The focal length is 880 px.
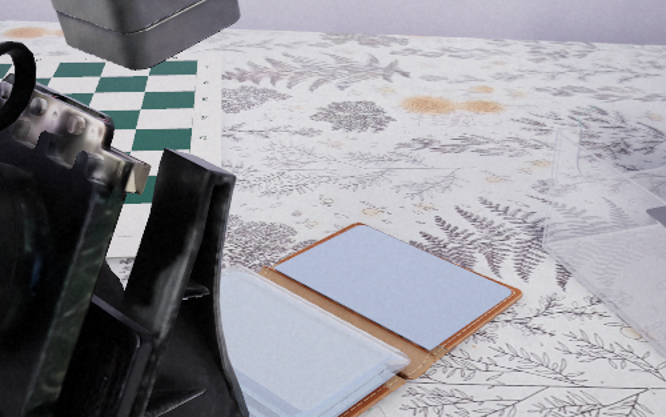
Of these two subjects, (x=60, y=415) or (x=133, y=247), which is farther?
(x=133, y=247)

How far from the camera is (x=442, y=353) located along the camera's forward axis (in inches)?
14.74

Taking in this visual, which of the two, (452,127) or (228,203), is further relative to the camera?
(452,127)

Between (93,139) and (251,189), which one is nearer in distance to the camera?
(93,139)

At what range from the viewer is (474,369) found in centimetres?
36.9

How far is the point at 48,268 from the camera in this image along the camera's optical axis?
0.241 metres

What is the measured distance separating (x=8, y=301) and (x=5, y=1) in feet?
2.224

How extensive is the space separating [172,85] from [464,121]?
0.223 meters

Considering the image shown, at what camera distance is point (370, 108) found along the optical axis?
0.636m

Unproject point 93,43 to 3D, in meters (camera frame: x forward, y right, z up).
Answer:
(0.246, -0.068, 0.047)

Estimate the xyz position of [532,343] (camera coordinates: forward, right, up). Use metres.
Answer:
(0.386, 0.087, -0.059)

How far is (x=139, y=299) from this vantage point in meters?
0.252

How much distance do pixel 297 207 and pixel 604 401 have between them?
0.681ft

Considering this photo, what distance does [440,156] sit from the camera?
563mm

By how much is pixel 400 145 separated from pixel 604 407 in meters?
0.264

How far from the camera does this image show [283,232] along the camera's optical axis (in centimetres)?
47.0

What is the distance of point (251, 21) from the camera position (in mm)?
824
